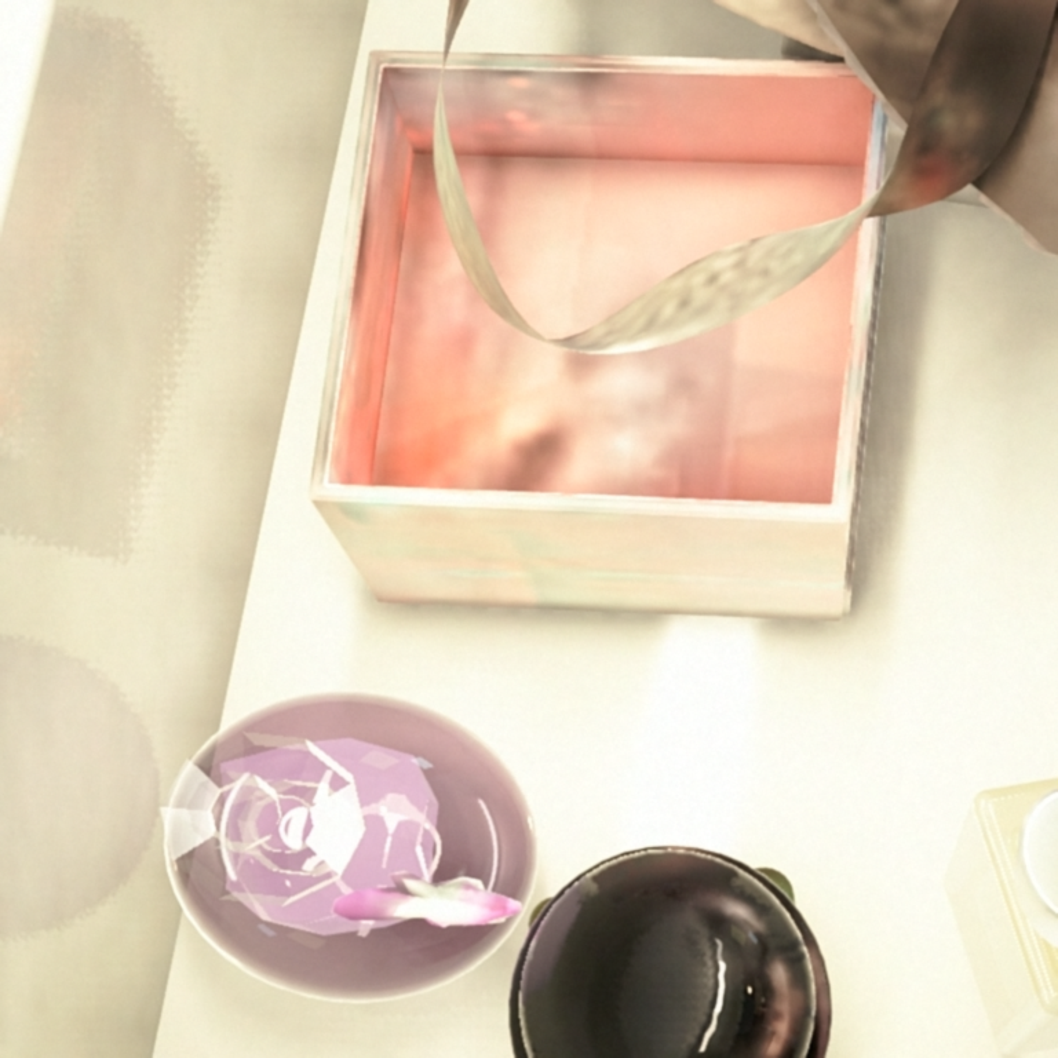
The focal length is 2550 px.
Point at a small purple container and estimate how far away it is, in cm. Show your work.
Location: (362, 900)
Edge pixels: (335, 690), (368, 1002)
Size in the image = √((368 − 335)² + (1002 − 690)²) = 314 px
True size ≈ 5.0 cm
Depth = focal length × true size / size in the image = 2550 × 5.0 / 314 = 40.6 cm
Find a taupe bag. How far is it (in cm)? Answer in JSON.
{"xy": [977, 106], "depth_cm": 34.5}
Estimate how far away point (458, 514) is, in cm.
39.0
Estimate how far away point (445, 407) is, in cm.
42.4
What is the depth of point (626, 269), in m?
0.42
